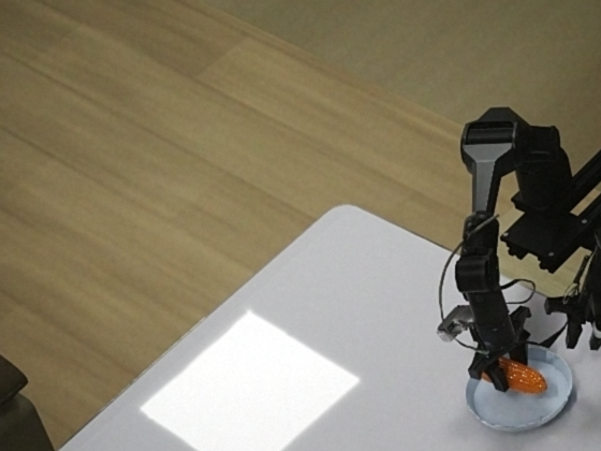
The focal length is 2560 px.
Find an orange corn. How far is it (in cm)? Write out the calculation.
Position in the image: (523, 378)
Edge pixels: (515, 390), (525, 365)
Span in pixels = sqrt((525 - 515)**2 + (390 - 365)**2) = 27 px
Real span ~ 4.4 cm
Distance = focal length * real span / span in pixels = 2560 * 4.4 / 27 = 417.2 cm
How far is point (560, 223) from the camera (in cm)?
452.1
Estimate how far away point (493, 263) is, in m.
4.023
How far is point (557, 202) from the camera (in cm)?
450.8
